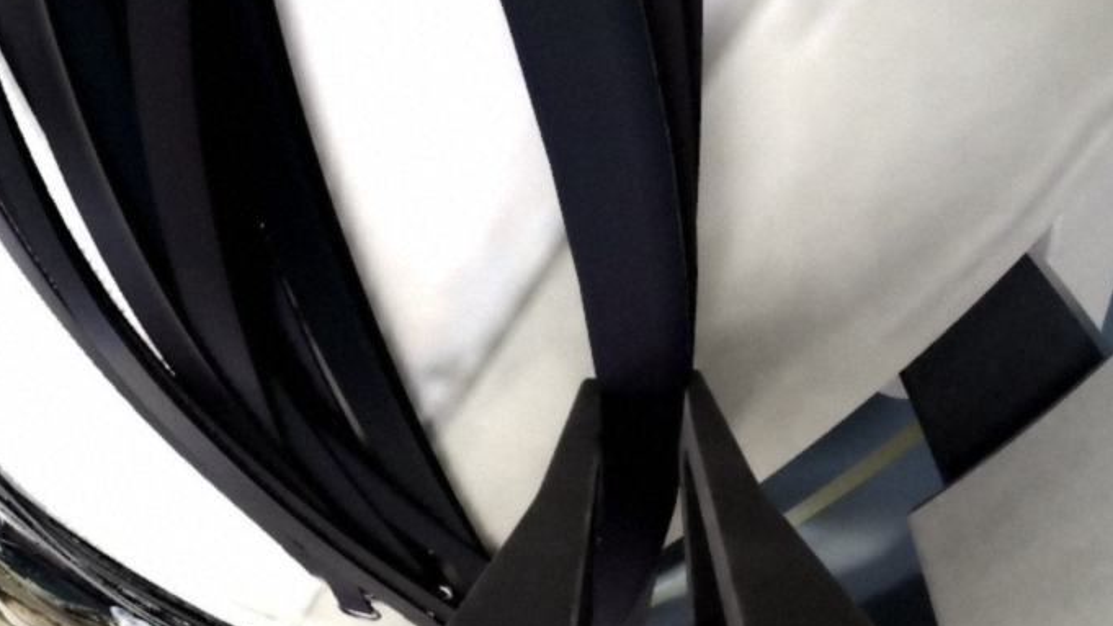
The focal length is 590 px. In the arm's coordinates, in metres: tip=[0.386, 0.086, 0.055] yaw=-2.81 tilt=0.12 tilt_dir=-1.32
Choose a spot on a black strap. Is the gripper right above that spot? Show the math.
Black strap: at (231, 0)
Going straight down, the gripper lands at: (636, 315)
Offset right in the picture ~ -0.072 m
Offset up in the picture ~ 0.079 m
Picture right, in the arm's axes = (cos(yaw), sin(yaw)) = (cos(-2.81), sin(-2.81)) = (-0.946, -0.326)
Picture up, in the arm's axes = (-sin(yaw), cos(yaw)) = (0.326, -0.946)
Move = offset right * picture right + offset up * picture up = -0.072 * (-0.946, -0.326) + 0.079 * (0.326, -0.946) = (0.094, -0.051) m
Target = tip + move = (0.386, 0.086) + (0.094, -0.051) = (0.480, 0.035) m
Length of the move = sqrt(0.094**2 + (-0.051)**2) = 0.107 m
Lined up (within 0.02 m)? 0.107 >= 0.02, so no
